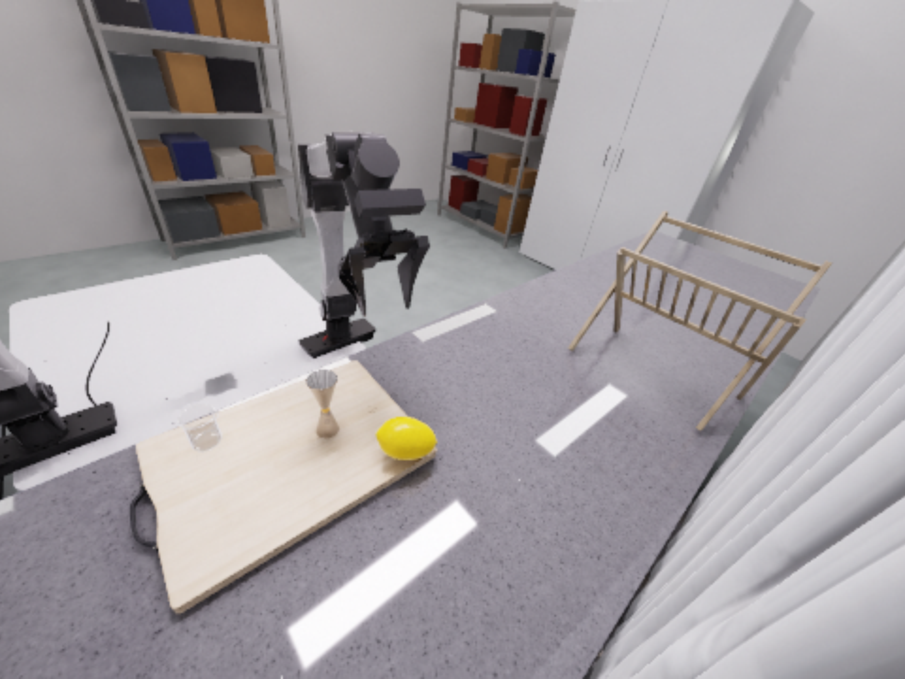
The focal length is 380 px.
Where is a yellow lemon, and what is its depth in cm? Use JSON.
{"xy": [411, 444], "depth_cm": 56.6}
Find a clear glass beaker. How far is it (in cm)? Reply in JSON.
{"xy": [202, 421], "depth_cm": 59.2}
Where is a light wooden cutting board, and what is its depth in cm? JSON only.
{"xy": [274, 468], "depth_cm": 56.8}
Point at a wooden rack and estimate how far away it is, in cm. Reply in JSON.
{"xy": [698, 283], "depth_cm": 67.0}
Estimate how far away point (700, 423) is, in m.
0.734
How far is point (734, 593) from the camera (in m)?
0.229
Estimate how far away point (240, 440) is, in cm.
60.1
